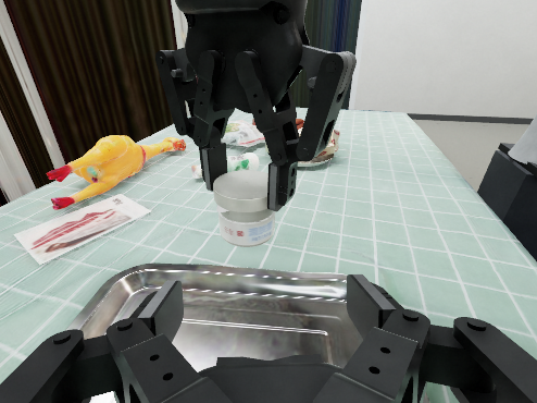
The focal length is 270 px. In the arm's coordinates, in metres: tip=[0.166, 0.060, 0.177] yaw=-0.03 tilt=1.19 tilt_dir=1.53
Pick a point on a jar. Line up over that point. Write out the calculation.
Jar: pixel (230, 231)
Spot straight below the gripper: (263, 379)
Gap right in the picture ≈ -0.023 m
Gap up in the picture ≈ 0.071 m
Picture right, in the arm's axes = (cos(yaw), sin(yaw)) = (cos(-0.03), sin(-0.03)) = (1.000, -0.030)
Picture up, in the arm's axes = (-sin(yaw), cos(yaw)) = (0.030, 1.000)
Move = gap right · picture right + gap up · picture up = -0.023 · (1.000, -0.030) + 0.071 · (0.030, 1.000) = (-0.021, 0.072) m
Target = tip + move = (0.166, 0.060) + (-0.021, 0.072) = (0.145, 0.132) m
Distance to move = √((-0.021)² + 0.072²) = 0.075 m
Already lined up (within 0.02 m)? 0.075 ≥ 0.02, so no
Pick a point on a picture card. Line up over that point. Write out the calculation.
Picture card: pixel (117, 207)
Spot straight below the gripper: (263, 379)
Gap right in the picture ≈ -0.206 m
Gap up in the picture ≈ 0.242 m
Picture right, in the arm's axes = (cos(yaw), sin(yaw)) = (cos(-0.03), sin(-0.03)) = (1.000, -0.030)
Picture up, in the arm's axes = (-sin(yaw), cos(yaw)) = (0.030, 1.000)
Move = gap right · picture right + gap up · picture up = -0.206 · (1.000, -0.030) + 0.242 · (0.030, 1.000) = (-0.199, 0.248) m
Target = tip + move = (0.166, 0.060) + (-0.199, 0.248) = (-0.033, 0.308) m
Distance to move = √((-0.199)² + 0.248²) = 0.318 m
Already lined up (within 0.02 m)? 0.318 ≥ 0.02, so no
